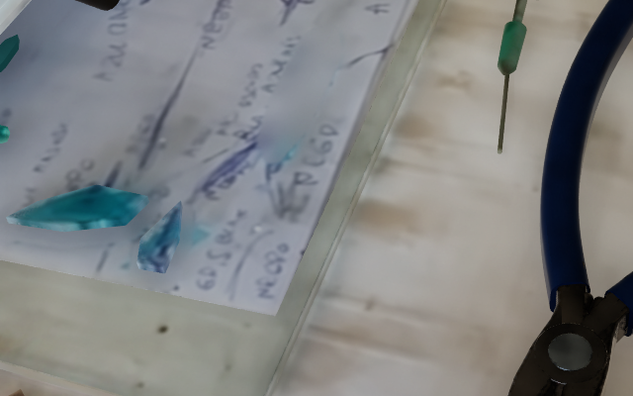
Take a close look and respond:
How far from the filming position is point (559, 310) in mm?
361

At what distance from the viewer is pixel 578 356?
0.350 m

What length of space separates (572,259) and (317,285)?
0.069 m

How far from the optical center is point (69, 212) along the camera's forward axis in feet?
1.331

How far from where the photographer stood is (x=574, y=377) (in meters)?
0.348

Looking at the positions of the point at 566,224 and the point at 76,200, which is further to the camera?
the point at 76,200

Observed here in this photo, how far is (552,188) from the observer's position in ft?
1.260

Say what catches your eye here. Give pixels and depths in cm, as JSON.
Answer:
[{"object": "blue handled nippers", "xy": [584, 340], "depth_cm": 35.3}, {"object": "syringe", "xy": [510, 46], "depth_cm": 43.1}]

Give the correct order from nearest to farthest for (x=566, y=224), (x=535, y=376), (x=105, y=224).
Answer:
(x=535, y=376)
(x=566, y=224)
(x=105, y=224)

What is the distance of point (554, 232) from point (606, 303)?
0.083 ft

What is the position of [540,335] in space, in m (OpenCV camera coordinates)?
(0.056, 0.035, 0.356)

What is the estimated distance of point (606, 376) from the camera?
0.349 m

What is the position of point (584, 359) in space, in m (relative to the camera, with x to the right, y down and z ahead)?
(0.066, 0.040, 0.350)

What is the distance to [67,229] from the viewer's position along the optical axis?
40.4 cm

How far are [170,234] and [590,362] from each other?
12.2 cm

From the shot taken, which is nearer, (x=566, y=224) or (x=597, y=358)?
(x=597, y=358)

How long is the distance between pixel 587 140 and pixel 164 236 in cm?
12.3

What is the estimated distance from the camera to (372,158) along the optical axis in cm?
41.1
